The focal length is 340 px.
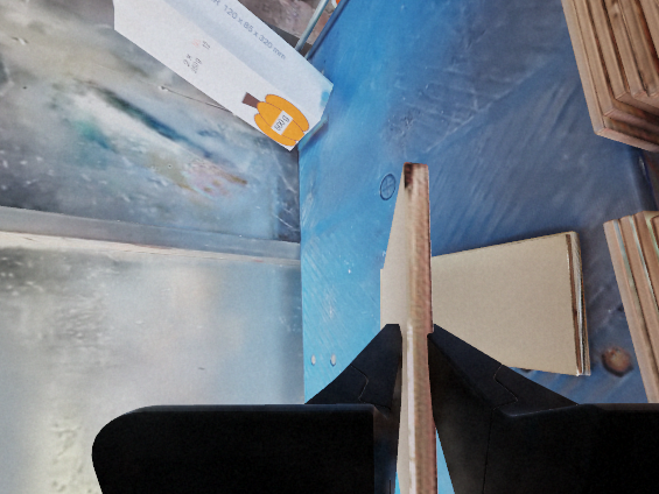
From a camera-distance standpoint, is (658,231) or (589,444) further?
(658,231)

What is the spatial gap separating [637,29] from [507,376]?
0.794 feet

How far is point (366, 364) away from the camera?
0.071m

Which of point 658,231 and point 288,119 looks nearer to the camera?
point 658,231

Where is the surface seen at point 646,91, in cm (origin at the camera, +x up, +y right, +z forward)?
(8.8, 18.0, 17.3)

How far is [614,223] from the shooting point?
0.185m

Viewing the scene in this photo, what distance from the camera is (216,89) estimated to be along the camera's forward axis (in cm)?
65.6

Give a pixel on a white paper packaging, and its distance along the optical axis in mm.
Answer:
(250,51), 607 mm

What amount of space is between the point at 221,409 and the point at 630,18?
0.286m

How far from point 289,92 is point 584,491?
26.16 inches

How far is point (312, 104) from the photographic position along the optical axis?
0.639m

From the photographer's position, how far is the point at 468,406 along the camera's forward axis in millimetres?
60

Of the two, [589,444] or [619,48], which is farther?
[619,48]

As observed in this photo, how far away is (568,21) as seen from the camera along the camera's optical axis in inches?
8.65

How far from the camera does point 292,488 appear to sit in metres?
0.034

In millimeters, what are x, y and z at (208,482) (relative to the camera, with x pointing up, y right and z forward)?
(-25, -12, 36)

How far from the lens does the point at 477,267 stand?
311 millimetres

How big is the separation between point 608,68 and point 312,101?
51.2 cm
